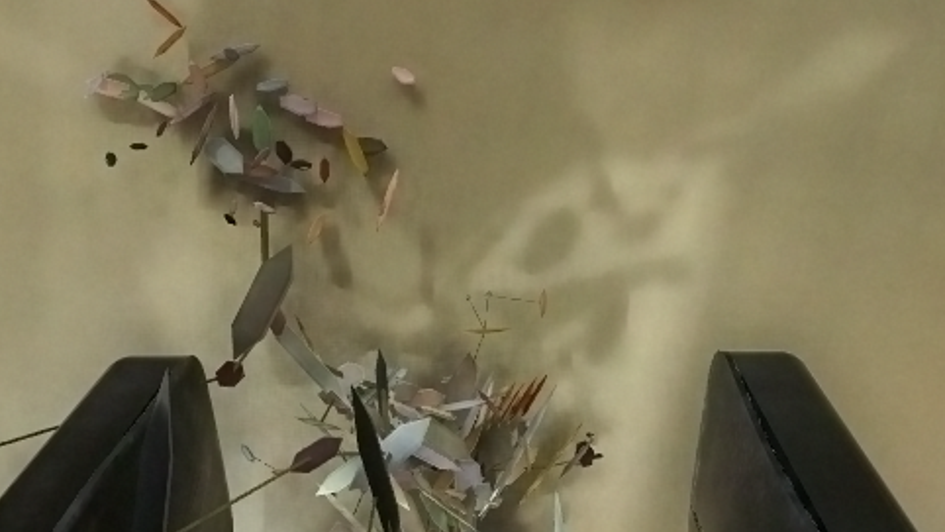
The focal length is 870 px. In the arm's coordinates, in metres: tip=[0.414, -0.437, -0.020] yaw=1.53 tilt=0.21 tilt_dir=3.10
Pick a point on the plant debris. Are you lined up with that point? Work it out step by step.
Plant debris: pixel (228, 165)
Going straight down, the gripper lands at: (464, 402)
Offset right in the picture ~ -0.022 m
Offset up in the picture ~ 0.024 m
Picture right, in the arm's axes = (cos(yaw), sin(yaw)) = (cos(1.53), sin(1.53)) = (0.041, 0.999)
Picture up, in the arm's axes = (-sin(yaw), cos(yaw)) = (-0.999, 0.041)
Move = offset right * picture right + offset up * picture up = -0.022 * (0.041, 0.999) + 0.024 * (-0.999, 0.041) = (-0.025, -0.021) m
Target = tip + move = (0.414, -0.437) + (-0.025, -0.021) = (0.389, -0.458) m
Distance to move = sqrt((-0.025)**2 + (-0.021)**2) = 0.033 m
Lined up (within 0.02 m)? 0.033 >= 0.02, so no
